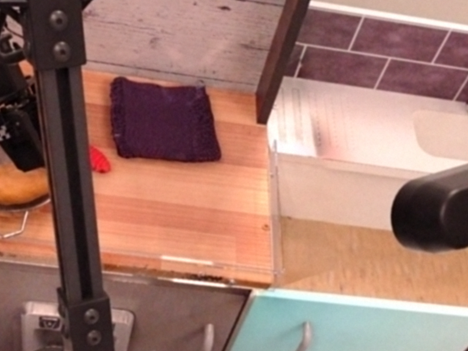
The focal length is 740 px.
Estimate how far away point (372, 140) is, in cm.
82.3
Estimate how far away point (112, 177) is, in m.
0.74
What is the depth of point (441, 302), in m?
0.86
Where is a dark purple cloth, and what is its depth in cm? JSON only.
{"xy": [149, 106], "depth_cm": 78.6}
